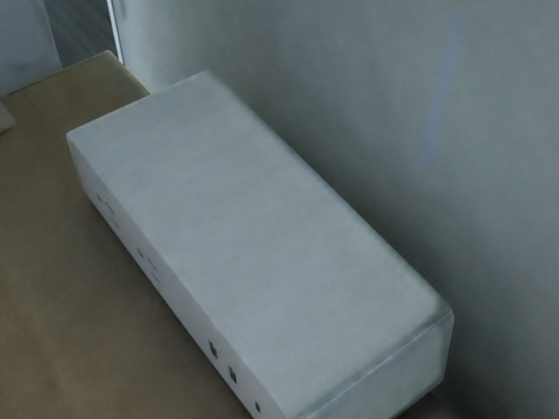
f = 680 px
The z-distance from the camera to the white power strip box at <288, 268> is 0.271m.
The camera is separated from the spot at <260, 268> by 0.271m.
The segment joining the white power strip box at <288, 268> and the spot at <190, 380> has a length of 0.074m.
